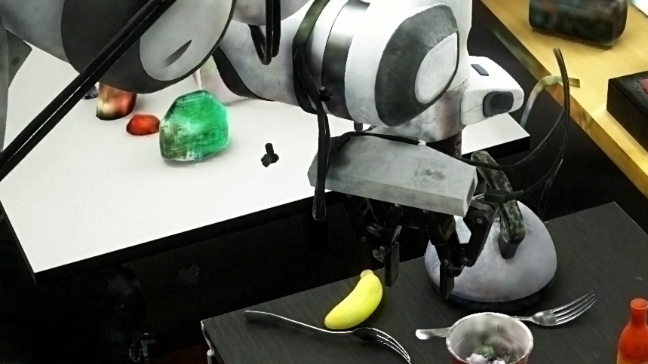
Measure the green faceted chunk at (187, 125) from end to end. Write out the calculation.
Actual size ~ 9.1 cm
Edge pixels: (159, 125), (228, 125)
Size in the image = 228 - 159 = 69 px
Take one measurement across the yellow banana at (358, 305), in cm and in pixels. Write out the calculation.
Actual size ~ 3.1 cm
Edge pixels: (347, 297), (370, 315)
Size in the image = sqrt((370 - 347)**2 + (315 - 297)**2) = 29 px
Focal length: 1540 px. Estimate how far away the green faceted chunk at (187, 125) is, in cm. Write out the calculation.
Distance from the camera = focal length * actual size / size in the image = 1540 * 9.1 / 69 = 203.1 cm
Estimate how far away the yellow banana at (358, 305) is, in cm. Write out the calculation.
Distance from the camera = focal length * actual size / size in the image = 1540 * 3.1 / 29 = 164.6 cm
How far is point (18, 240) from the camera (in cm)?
187.9
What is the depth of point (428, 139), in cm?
126.2
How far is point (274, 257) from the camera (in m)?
2.954
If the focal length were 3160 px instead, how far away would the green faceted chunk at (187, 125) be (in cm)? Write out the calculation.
Distance from the camera = focal length * actual size / size in the image = 3160 * 9.1 / 69 = 416.8 cm
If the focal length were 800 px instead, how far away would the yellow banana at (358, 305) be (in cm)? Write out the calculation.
Distance from the camera = focal length * actual size / size in the image = 800 * 3.1 / 29 = 85.5 cm
